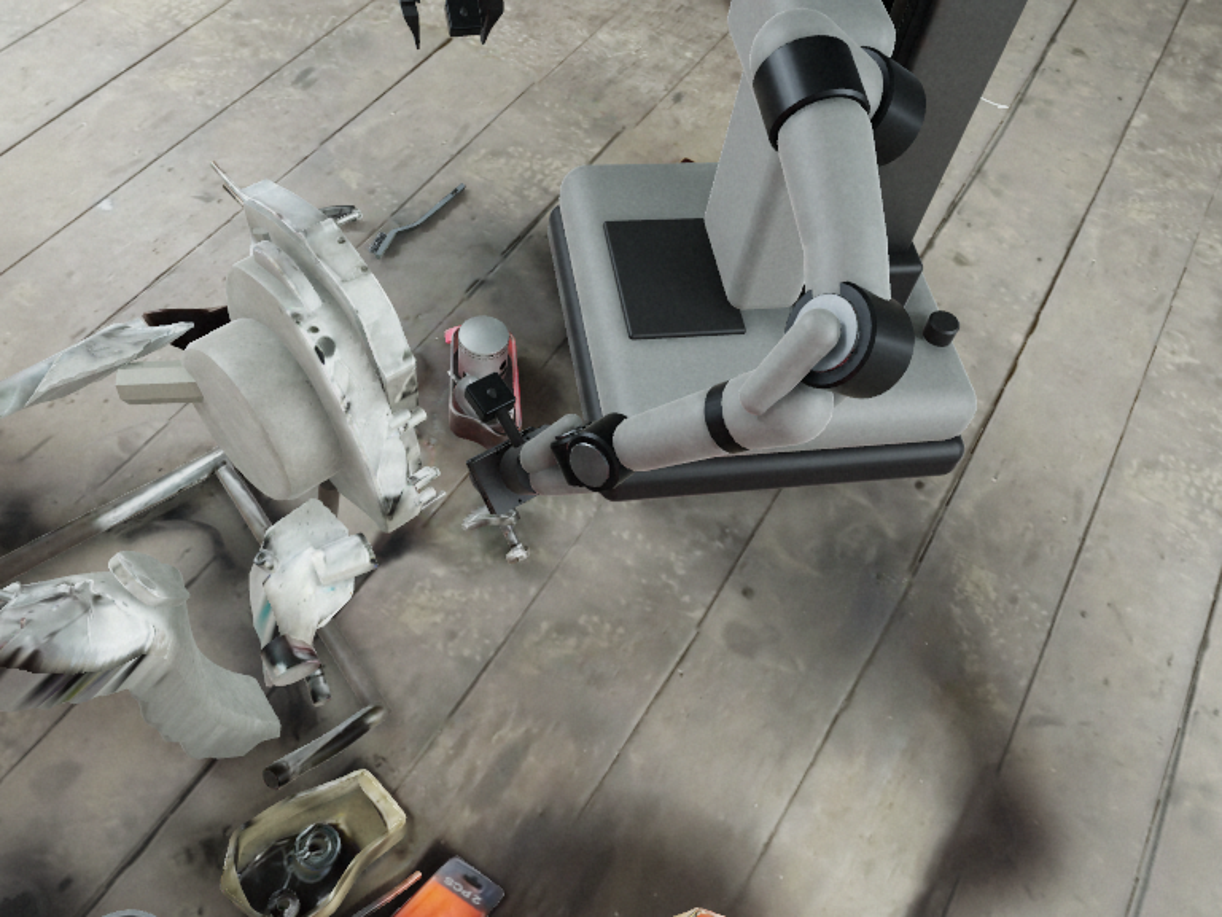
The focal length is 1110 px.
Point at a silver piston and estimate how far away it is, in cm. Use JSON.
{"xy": [481, 335], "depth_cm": 146.3}
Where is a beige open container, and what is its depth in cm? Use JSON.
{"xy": [341, 799], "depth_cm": 118.2}
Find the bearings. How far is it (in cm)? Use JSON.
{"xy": [299, 846], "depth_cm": 114.1}
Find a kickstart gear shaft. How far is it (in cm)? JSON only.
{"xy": [484, 518], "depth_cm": 135.8}
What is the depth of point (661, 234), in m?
1.447
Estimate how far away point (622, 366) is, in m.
1.328
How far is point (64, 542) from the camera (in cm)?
128.9
